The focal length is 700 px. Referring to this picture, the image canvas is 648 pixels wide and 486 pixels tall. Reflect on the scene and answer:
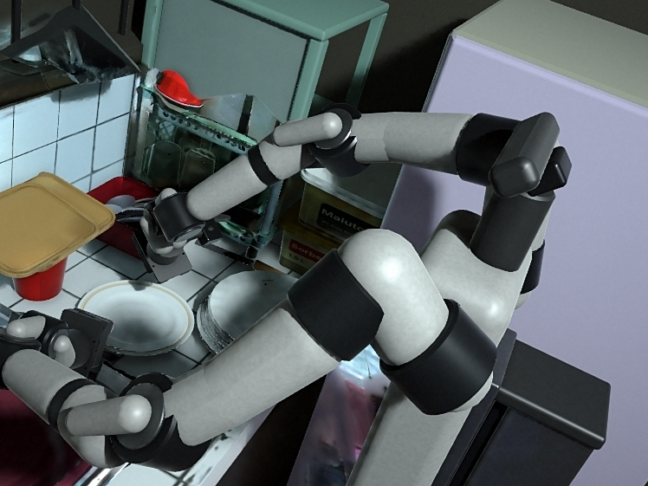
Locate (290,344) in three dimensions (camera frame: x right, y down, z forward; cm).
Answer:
(-2.9, 8.9, 61.8)

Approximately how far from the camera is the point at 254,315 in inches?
50.39

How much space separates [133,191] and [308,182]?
404 millimetres

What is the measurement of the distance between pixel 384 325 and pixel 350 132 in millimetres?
400

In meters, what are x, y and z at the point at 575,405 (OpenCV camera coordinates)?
(0.280, 0.180, 0.784)

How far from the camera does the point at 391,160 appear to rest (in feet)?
3.107

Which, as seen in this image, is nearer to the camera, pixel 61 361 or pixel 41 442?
pixel 61 361

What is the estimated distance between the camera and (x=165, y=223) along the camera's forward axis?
105.8 centimetres

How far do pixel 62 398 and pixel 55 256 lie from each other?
17.29 inches

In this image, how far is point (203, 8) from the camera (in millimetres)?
1313

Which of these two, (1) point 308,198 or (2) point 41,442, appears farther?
(1) point 308,198

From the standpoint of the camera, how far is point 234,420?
65.3 cm

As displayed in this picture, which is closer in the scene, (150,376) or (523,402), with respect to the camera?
(150,376)

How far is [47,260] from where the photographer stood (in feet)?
3.667

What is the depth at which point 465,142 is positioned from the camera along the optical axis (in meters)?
0.854

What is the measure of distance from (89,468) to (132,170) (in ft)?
2.356

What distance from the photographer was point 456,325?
2.057 feet
